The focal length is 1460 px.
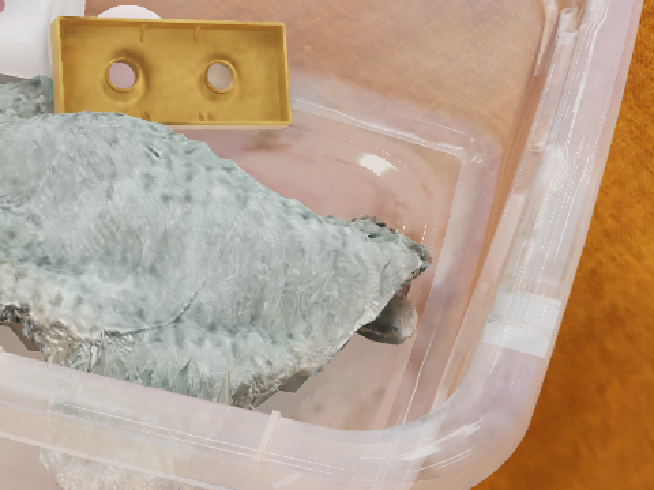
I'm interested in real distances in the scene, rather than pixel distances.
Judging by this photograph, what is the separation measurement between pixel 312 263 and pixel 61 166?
8.8 centimetres

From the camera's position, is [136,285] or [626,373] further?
[626,373]

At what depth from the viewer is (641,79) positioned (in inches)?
23.34

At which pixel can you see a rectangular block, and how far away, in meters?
[177, 83], 0.536 meters

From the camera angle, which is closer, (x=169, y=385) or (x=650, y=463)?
(x=169, y=385)

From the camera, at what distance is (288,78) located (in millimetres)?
545

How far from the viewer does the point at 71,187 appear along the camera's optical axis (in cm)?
46.8

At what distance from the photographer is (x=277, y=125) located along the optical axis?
54.3 centimetres

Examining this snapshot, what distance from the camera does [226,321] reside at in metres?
0.46

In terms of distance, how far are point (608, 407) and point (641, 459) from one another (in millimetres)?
20

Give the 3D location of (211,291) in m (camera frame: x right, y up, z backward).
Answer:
(-0.036, -0.015, -0.457)

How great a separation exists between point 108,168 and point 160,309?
0.163ft

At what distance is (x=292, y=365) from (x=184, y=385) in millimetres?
34

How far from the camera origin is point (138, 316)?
449 millimetres

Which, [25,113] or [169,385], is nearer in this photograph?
[169,385]

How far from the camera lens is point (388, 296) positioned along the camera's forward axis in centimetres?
46.4

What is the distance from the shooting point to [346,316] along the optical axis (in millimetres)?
461

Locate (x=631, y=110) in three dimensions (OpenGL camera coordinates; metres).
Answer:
(0.121, 0.053, -0.581)
